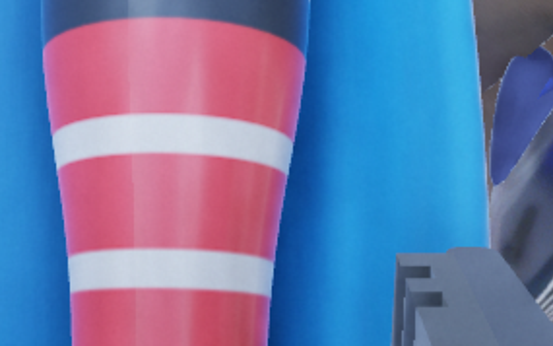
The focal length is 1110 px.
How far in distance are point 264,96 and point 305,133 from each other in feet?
0.059

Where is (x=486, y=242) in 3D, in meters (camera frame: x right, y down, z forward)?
(0.023, 0.008, 0.123)

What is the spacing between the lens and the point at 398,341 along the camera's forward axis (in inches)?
3.06

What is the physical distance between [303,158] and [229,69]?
0.023 m

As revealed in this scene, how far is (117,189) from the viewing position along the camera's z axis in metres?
0.108

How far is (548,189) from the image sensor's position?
0.698 metres

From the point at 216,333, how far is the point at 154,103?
23mm

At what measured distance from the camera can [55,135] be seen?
11.6 cm

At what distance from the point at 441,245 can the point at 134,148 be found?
3.6cm

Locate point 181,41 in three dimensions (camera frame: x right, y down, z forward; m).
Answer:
(-0.009, -0.013, 0.108)

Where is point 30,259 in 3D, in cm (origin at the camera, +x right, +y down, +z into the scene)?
(-2.8, 1.0, 12.5)

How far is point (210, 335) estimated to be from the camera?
0.108 metres

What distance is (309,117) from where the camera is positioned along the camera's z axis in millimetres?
130

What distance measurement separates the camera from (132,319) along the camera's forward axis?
10.7cm

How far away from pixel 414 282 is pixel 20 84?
6.9 cm

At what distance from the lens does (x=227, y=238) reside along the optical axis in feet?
0.360

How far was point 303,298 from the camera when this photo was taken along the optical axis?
12.6 centimetres
